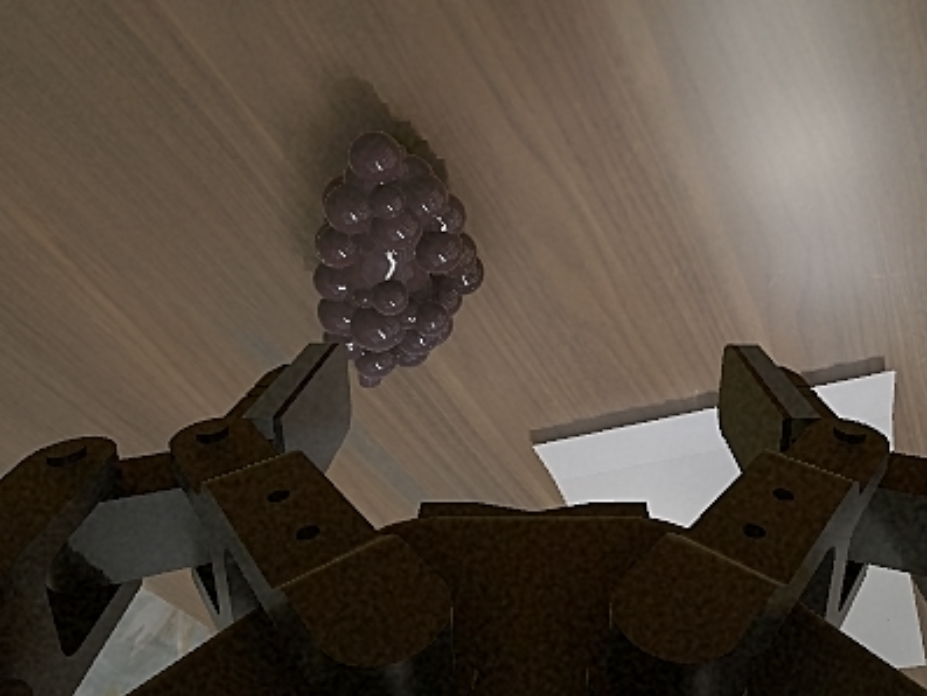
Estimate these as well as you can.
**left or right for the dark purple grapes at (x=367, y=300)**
left

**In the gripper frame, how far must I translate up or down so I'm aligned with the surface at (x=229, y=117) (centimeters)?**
5.1 up

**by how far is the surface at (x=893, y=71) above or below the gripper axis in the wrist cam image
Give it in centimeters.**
7.1 up

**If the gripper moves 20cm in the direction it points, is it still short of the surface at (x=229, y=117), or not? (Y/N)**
N.

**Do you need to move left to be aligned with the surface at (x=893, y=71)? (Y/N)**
N.

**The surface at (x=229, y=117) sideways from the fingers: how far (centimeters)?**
13.9 to the left

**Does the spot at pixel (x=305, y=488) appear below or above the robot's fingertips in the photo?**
Below.

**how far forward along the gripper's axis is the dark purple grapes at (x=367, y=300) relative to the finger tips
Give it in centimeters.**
12.9

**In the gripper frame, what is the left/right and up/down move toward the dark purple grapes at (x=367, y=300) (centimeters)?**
7.5 to the left, 2.4 down

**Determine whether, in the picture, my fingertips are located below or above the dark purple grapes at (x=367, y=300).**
Below.

